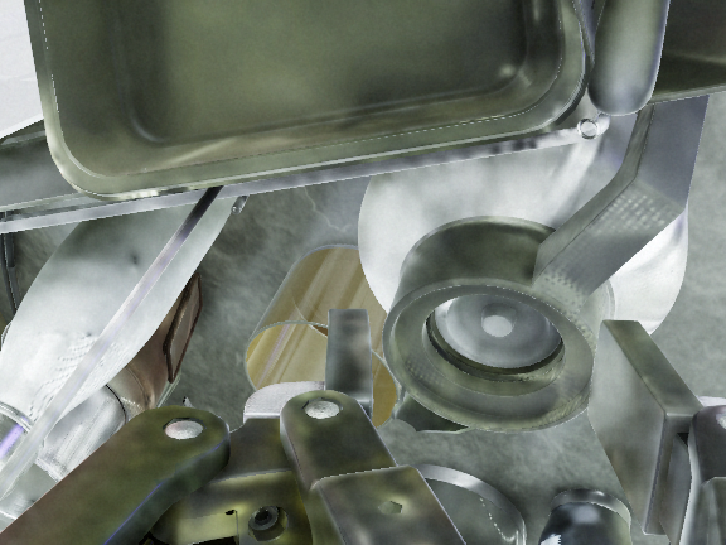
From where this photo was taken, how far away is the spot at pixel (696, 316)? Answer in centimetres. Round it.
Approx. 54 cm
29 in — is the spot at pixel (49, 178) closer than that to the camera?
Yes
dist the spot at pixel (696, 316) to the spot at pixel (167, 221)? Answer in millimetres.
Approx. 331 mm
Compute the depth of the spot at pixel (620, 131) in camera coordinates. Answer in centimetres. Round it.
Approx. 39 cm
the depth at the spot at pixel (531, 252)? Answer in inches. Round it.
Approx. 14 in
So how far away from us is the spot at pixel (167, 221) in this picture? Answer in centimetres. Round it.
Approx. 49 cm
